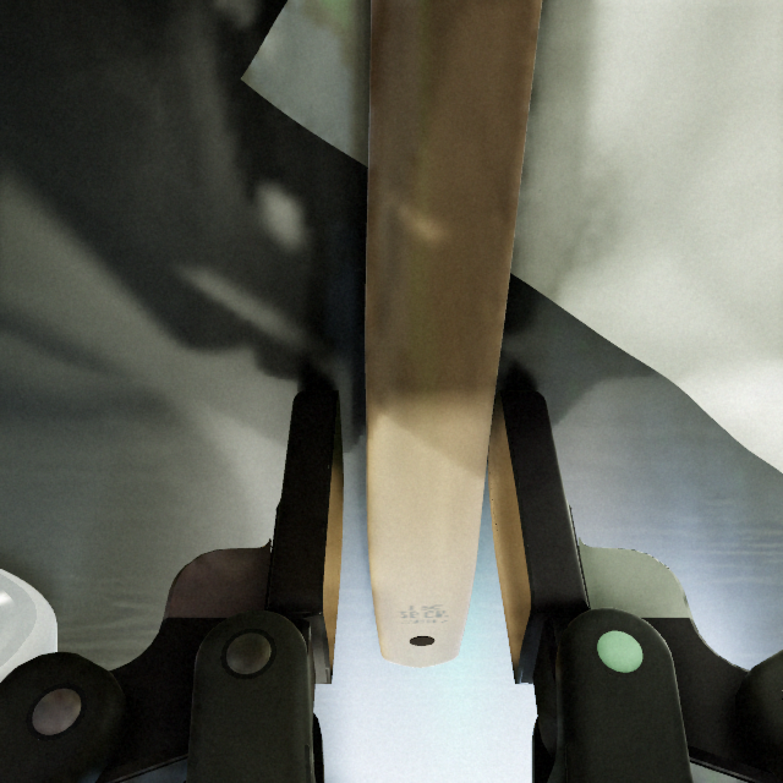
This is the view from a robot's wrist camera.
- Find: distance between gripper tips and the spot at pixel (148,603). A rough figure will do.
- Approx. 4 inches.
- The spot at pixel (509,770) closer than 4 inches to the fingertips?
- No.
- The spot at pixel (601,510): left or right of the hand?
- Right.
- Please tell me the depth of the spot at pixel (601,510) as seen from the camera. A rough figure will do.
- Approx. 6 inches.
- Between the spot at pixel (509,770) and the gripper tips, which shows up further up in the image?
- The gripper tips.
